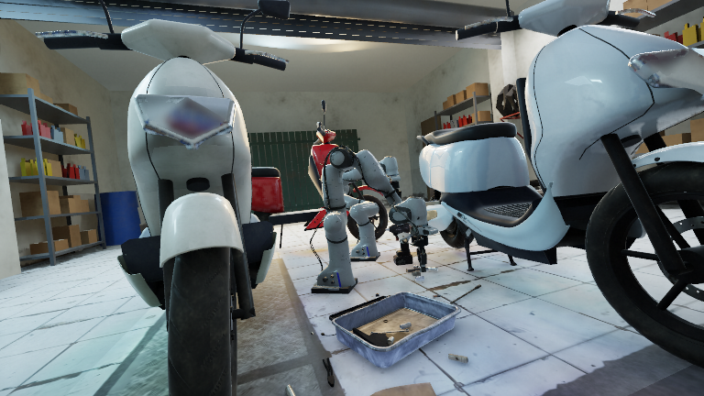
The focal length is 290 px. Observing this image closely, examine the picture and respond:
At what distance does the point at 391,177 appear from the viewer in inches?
79.01

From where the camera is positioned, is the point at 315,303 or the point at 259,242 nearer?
the point at 259,242

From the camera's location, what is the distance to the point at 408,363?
0.836 metres

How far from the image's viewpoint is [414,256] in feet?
6.759

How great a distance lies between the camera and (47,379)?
94.5cm

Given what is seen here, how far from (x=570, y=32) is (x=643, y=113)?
0.387 metres

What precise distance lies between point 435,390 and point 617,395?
0.388 metres

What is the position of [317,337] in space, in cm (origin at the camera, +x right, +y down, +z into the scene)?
(-12.2, 49.7, 103.9)

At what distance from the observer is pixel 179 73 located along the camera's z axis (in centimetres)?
73.1

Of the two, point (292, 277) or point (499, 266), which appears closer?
point (499, 266)

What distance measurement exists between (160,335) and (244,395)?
0.645m

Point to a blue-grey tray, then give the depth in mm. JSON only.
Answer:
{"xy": [436, 313], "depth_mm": 1086}

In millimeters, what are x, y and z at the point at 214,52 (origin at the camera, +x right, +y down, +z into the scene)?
(-447, -470, 946)

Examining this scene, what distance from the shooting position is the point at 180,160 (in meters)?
0.653

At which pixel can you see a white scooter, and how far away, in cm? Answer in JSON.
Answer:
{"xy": [624, 100], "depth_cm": 71.7}

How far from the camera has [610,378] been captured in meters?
0.698

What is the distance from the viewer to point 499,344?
0.885 metres

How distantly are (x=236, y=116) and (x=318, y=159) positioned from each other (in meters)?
1.827

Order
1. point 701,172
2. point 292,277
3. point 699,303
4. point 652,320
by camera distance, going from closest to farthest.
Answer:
point 701,172 → point 652,320 → point 699,303 → point 292,277
